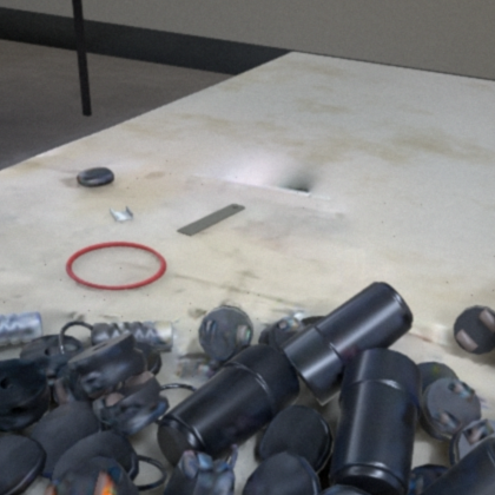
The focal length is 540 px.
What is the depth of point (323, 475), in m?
0.171
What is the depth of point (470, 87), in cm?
96.3
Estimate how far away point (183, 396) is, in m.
0.195
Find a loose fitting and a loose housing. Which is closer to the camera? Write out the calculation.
Loose fitting: at (230, 321), depth ≈ 20.6 cm
Loose housing: at (357, 319), depth ≈ 18.2 cm
Compare the depths: 18.2 < 20.6
Answer: loose housing
